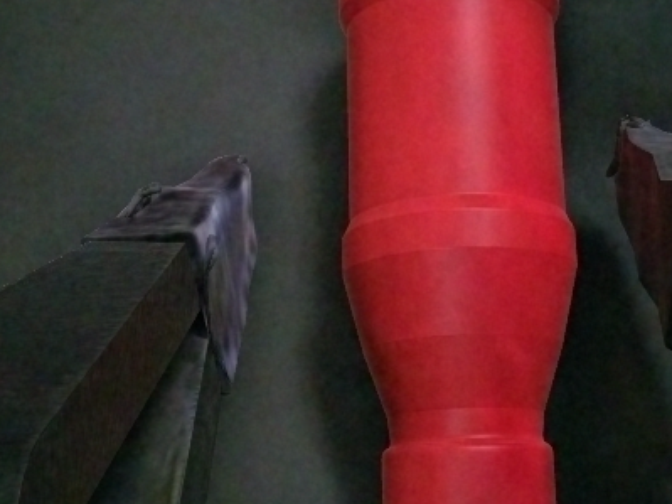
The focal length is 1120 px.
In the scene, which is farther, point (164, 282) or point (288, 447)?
point (288, 447)

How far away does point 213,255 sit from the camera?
4.92 inches

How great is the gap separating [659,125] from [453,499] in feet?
0.218

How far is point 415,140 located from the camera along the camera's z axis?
135 mm

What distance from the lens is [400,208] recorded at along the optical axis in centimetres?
13.4

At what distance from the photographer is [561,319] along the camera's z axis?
0.137 metres

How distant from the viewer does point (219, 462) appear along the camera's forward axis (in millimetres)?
157

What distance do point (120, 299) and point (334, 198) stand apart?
0.061m

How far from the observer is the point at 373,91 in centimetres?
14.1

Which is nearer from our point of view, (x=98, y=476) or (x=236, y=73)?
(x=98, y=476)

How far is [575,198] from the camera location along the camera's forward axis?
0.160 meters

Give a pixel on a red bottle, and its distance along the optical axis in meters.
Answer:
(425,108), 0.136 meters

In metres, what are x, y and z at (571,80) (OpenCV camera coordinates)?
(0.035, -0.026, 0.164)

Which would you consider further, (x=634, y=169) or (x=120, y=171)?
(x=120, y=171)

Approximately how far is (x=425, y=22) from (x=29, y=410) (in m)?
0.074

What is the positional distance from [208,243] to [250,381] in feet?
0.123

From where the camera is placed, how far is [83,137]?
0.169 metres

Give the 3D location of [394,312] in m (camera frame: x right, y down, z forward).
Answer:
(0.007, 0.007, 0.133)
